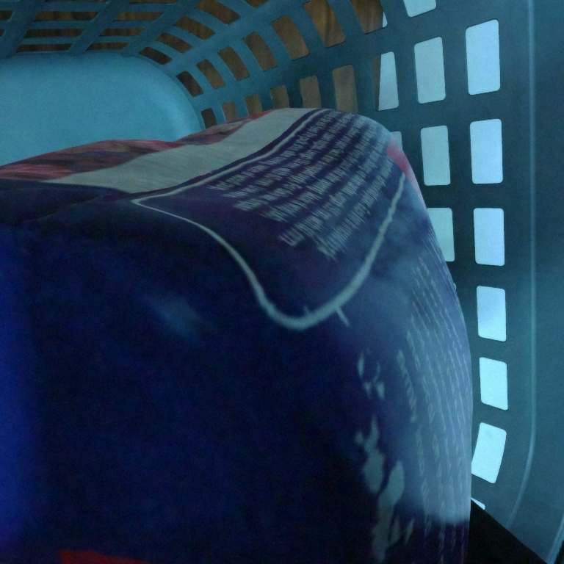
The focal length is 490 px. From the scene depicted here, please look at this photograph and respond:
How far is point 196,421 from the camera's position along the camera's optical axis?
0.030 m

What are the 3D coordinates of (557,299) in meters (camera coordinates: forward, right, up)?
(0.196, 0.110, -0.007)

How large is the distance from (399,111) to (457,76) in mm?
30

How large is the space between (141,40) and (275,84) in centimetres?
7.9

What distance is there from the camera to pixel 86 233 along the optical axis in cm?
2.8

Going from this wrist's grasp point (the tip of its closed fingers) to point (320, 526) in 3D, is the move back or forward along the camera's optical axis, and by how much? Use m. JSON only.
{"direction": "back", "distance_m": 0.055}

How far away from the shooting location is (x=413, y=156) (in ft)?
0.730

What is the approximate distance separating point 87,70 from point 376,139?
26.1cm

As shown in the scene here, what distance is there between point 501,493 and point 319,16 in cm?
39.5

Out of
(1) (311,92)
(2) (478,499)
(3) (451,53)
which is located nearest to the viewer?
(3) (451,53)

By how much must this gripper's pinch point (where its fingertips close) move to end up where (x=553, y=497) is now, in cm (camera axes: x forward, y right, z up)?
(12.5, 11.9, -5.1)

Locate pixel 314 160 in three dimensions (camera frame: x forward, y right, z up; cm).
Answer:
(7.0, 0.5, 1.7)

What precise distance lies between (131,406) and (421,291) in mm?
40

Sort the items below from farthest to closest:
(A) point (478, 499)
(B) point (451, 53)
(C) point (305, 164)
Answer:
1. (A) point (478, 499)
2. (B) point (451, 53)
3. (C) point (305, 164)

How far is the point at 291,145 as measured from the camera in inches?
2.93

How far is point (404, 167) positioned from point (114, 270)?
0.256 feet

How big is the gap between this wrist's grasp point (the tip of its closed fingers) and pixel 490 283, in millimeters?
161

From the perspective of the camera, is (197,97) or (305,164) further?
(197,97)

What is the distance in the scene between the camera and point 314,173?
0.210ft

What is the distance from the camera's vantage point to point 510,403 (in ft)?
0.739

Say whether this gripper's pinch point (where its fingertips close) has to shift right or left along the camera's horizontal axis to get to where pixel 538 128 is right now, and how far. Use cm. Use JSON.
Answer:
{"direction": "right", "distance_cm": 9.6}

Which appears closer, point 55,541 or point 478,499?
point 55,541

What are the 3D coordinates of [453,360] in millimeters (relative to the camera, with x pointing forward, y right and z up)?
(63, 22, -10)

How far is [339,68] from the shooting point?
1.490 feet

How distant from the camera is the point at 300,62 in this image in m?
0.248

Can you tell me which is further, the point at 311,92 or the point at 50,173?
the point at 311,92

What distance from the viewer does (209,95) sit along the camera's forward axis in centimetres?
30.6
